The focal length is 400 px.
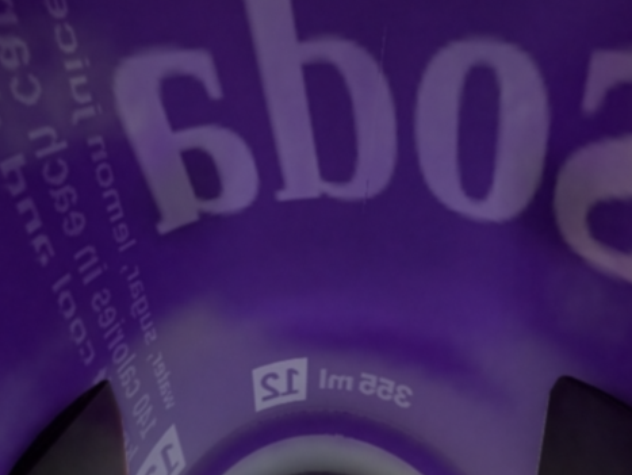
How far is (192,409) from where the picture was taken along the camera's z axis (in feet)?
0.238

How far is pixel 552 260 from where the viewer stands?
56 mm

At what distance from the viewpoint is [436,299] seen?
0.231ft

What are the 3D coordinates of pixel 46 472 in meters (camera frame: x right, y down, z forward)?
(-0.027, 0.023, 0.036)

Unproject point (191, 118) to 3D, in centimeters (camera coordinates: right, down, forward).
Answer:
(-1.6, -1.5, 5.1)

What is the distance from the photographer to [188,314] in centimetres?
6.3

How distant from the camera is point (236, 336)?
7.3cm

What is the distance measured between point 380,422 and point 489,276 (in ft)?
0.155

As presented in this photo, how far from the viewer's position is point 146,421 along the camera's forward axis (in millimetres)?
61

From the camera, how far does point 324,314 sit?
0.078 m

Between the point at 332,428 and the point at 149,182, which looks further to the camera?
the point at 332,428

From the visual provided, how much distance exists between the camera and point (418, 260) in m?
0.068

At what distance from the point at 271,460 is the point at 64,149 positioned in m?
0.081

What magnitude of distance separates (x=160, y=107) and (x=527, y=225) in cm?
4.9

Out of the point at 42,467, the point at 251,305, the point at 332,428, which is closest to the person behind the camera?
the point at 42,467

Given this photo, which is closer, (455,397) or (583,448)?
(583,448)

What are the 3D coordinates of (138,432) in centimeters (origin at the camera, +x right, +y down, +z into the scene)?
(-2.8, 3.1, 6.0)

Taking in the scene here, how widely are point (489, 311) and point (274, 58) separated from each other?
0.160ft

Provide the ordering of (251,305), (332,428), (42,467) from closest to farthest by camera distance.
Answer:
(42,467) → (251,305) → (332,428)

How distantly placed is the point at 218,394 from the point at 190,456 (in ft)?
0.047

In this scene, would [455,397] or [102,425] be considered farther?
[455,397]

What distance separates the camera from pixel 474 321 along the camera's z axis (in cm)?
6.8
